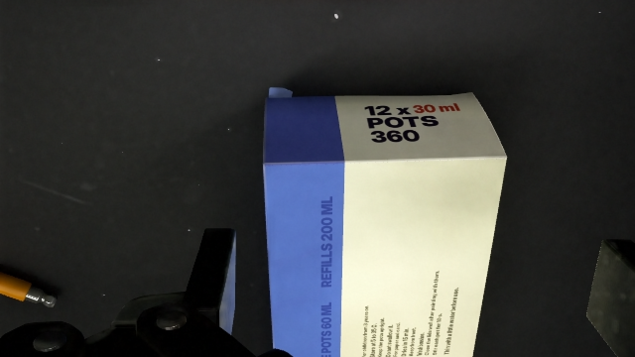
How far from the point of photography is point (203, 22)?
215mm

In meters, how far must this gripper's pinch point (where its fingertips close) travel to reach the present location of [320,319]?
0.07

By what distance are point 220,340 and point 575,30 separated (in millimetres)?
170

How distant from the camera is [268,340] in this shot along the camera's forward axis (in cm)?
29.3

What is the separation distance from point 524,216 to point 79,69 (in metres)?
0.17

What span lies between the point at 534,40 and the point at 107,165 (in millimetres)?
154

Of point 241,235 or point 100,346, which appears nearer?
point 100,346

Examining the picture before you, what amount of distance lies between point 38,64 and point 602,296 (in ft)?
0.59

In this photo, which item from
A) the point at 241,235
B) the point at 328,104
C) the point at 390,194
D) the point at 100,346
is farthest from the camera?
the point at 241,235

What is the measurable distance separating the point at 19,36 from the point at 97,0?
2.9cm

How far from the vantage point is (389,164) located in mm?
197

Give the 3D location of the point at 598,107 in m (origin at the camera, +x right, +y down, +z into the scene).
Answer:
(0.100, -0.025, 0.239)

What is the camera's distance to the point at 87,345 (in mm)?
114

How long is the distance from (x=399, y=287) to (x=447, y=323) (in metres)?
0.03

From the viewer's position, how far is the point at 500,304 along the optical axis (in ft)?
0.95

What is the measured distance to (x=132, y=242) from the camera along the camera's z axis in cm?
26.1

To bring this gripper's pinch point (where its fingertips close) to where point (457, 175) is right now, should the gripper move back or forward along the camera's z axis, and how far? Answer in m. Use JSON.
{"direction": "forward", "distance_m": 0.027}

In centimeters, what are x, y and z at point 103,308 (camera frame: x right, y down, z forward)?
(-8.8, 5.4, 27.8)

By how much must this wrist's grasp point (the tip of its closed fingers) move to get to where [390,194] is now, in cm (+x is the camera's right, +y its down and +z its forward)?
(-0.1, -1.3, 3.0)

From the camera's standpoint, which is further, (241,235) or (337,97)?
(241,235)

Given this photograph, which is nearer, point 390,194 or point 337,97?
point 390,194

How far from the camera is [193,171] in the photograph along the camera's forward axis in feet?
0.80

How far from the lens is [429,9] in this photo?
0.709 ft

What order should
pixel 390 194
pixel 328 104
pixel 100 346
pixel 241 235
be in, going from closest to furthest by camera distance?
1. pixel 100 346
2. pixel 390 194
3. pixel 328 104
4. pixel 241 235

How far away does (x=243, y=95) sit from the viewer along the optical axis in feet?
0.75

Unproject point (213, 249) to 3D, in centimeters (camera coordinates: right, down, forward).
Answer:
(-2.2, 1.5, 14.2)

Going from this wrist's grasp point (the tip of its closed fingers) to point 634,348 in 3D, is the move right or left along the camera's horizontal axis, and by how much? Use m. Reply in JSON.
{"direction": "right", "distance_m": 0.043}
